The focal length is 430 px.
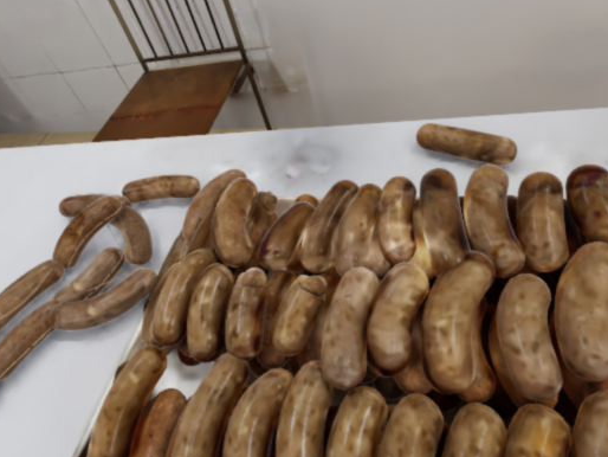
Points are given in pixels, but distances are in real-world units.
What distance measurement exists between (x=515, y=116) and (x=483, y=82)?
1097mm

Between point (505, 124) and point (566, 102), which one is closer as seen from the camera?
point (505, 124)

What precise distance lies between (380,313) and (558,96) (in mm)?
1512

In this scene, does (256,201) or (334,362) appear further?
(256,201)

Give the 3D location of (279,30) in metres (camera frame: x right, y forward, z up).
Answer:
(-0.088, 1.576, 0.715)

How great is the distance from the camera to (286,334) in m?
0.34

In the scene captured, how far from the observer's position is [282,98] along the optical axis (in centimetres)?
181.2

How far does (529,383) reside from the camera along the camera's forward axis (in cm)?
27.6

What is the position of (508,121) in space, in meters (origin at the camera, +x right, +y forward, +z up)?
(0.256, 0.555, 0.134)

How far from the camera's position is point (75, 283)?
49.9 cm

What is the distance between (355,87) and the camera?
167.7cm

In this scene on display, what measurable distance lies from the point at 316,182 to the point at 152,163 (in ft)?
0.93

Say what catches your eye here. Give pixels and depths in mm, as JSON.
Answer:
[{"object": "stacked sausage", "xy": [405, 300], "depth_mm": 323}]

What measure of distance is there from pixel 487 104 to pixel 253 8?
2.964 feet

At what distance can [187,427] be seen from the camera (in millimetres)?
307

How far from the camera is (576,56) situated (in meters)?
1.39

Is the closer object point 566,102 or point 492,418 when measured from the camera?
point 492,418

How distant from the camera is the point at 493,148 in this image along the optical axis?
488 millimetres
